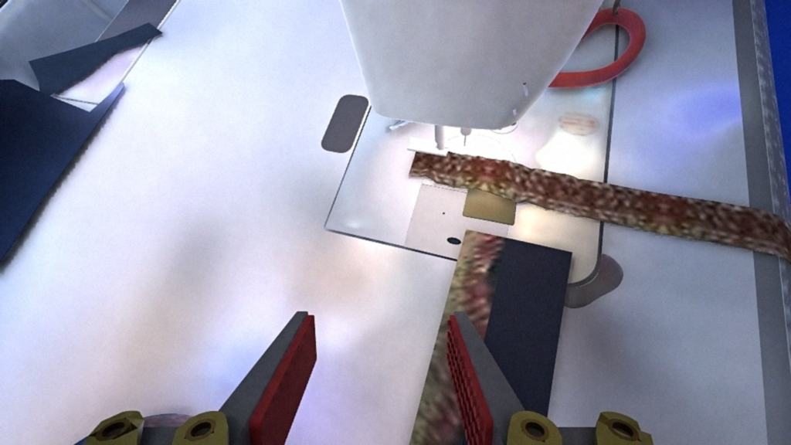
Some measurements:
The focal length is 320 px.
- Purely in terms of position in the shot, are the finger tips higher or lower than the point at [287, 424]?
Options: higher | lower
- higher
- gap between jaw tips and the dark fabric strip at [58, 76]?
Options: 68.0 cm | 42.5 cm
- 42.5 cm
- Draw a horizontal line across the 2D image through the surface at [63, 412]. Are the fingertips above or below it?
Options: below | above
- above
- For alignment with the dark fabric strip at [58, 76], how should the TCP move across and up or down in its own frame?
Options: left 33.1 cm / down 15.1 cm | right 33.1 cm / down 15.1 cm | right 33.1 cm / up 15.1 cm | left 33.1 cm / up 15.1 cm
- left 33.1 cm / up 15.1 cm
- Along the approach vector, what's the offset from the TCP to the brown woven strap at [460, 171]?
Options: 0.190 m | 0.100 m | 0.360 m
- 0.100 m
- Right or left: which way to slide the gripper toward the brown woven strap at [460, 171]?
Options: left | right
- right
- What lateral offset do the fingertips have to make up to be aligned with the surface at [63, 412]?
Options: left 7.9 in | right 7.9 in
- left 7.9 in
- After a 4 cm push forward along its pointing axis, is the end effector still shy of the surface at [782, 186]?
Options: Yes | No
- Yes
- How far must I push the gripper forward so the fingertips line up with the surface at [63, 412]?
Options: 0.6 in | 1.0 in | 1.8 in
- 1.8 in
